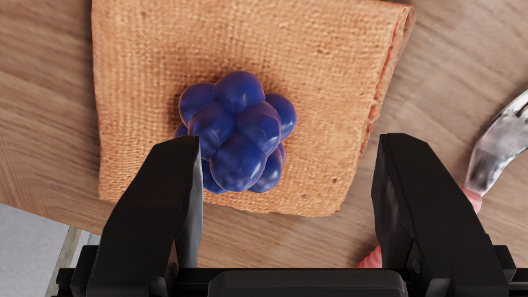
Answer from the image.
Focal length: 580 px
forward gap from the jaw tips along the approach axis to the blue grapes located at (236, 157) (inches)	1.1
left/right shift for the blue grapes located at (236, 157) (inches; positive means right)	-0.6
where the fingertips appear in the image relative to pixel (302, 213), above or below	above
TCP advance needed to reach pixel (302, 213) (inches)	2.3
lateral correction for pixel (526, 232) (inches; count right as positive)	+4.6
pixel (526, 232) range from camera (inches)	10.7
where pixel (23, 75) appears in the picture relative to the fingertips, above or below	above
